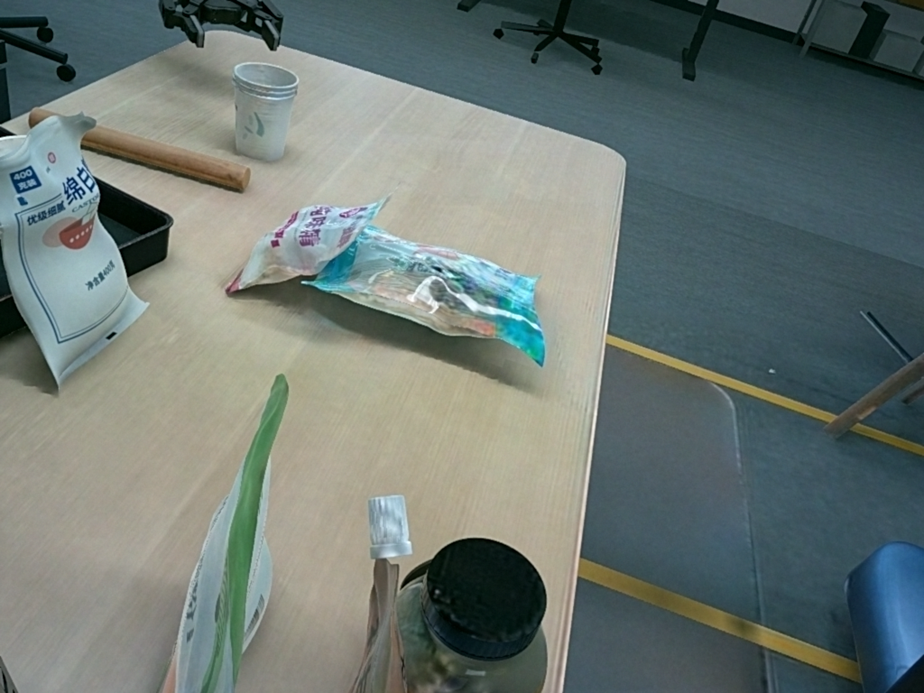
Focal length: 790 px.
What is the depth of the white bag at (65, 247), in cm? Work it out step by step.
Real size: about 17.8 cm
Edges: (31, 129), (96, 353)
Size in the image = sqrt((96 - 31)^2 + (353 - 129)^2) = 233 px
Depth = focal length * real size / size in the image = 790 * 17.8 / 233 = 60.4 cm
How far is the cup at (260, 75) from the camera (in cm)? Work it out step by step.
Real size: about 7.2 cm
Edges: (233, 71), (298, 82)
Size in the image = sqrt((298 - 233)^2 + (82 - 71)^2) = 66 px
Depth = focal length * real size / size in the image = 790 * 7.2 / 66 = 86.2 cm
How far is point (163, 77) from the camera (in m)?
1.07
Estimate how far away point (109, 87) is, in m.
1.01
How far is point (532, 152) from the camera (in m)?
1.17
